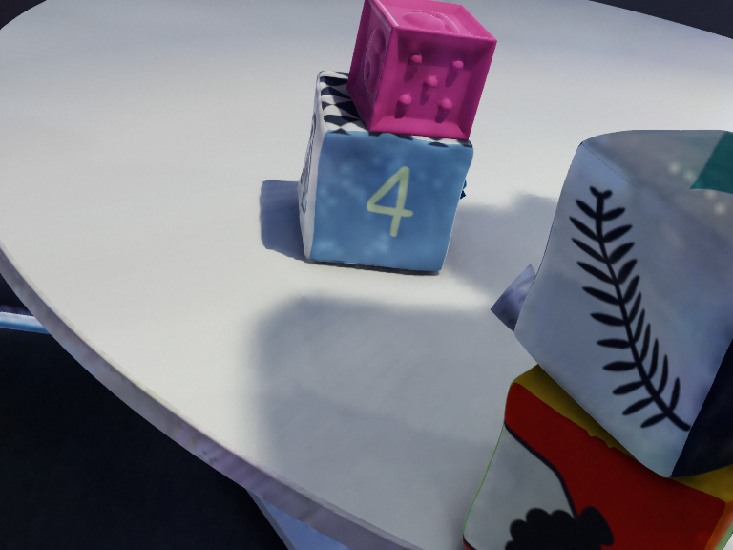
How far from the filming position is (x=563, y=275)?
30.4 cm

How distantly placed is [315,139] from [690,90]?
1.916 feet

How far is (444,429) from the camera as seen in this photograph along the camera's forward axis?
1.328ft

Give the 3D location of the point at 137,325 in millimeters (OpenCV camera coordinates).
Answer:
(-104, 23, 426)

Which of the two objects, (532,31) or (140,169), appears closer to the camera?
(140,169)

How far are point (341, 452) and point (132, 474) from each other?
1047mm

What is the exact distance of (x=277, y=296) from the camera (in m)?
0.47

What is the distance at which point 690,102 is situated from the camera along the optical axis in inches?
35.00

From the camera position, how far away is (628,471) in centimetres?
29.1

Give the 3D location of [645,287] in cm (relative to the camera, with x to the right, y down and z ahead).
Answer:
(8.0, 0.4, 26.8)

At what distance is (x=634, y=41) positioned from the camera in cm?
104.8

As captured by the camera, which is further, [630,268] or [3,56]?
[3,56]

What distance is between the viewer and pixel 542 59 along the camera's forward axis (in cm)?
91.7

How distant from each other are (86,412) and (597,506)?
125.4cm

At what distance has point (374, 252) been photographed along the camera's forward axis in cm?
50.1

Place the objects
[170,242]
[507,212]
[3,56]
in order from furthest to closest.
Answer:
[3,56] > [507,212] > [170,242]

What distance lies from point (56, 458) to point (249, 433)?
106.7 cm
